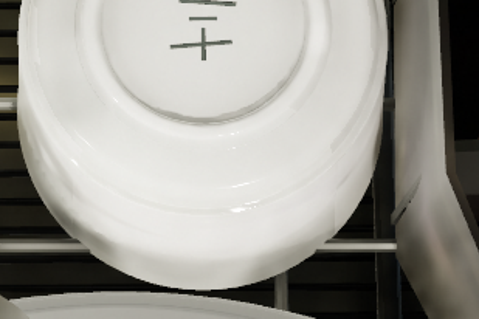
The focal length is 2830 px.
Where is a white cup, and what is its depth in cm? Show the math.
Position in the image: (166, 48)
Opposite edges: (18, 71), (384, 78)
Apparent size = sqrt((384 - 18)^2 + (78 - 71)^2) = 366 px
Physical size ≈ 7.7 cm
Depth = focal length * physical size / apparent size = 2830 * 7.7 / 366 = 59.5 cm
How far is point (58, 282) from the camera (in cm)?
71.8
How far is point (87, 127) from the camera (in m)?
0.586
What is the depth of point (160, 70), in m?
0.587
